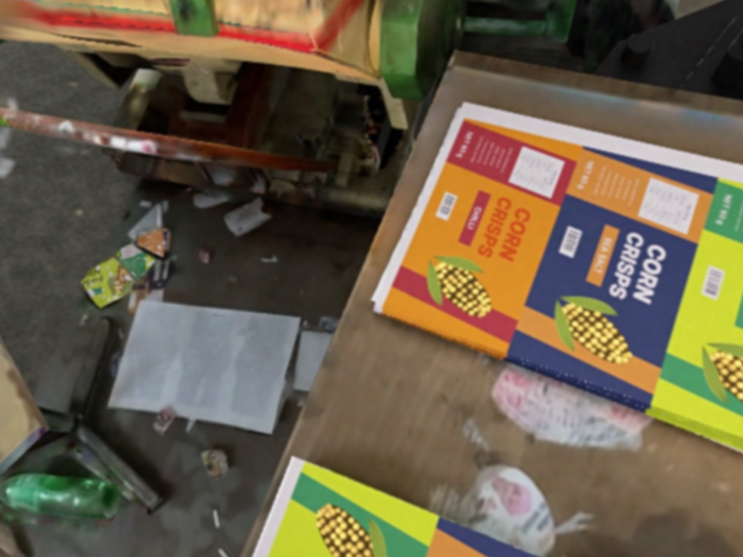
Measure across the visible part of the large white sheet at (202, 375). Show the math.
Real size ~ 30.2 cm
Endpoints: (195, 421), (215, 307)
Apparent size = sqrt((215 - 195)**2 + (421 - 307)**2) = 116 px
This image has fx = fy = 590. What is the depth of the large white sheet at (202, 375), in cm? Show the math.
Distance from the camera = focal length * real size / apparent size = 590 * 30.2 / 116 = 153.6 cm
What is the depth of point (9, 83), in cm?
204.1
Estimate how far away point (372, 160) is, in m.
1.413
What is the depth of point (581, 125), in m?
0.769
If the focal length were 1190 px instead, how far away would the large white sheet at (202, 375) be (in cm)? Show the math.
Distance from the camera = focal length * real size / apparent size = 1190 * 30.2 / 116 = 309.8 cm
